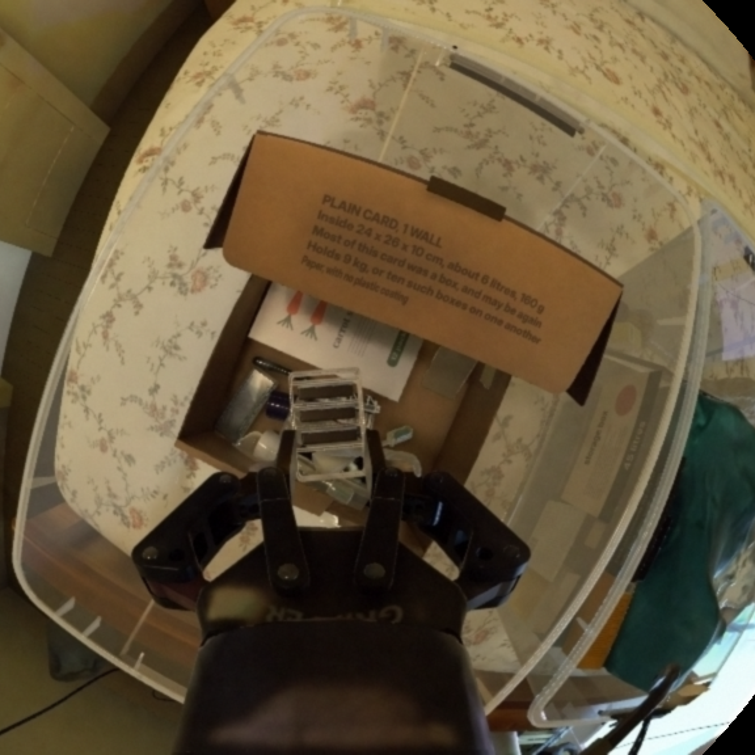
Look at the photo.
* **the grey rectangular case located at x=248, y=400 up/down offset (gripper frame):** 0.075 m down
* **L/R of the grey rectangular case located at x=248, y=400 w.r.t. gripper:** left
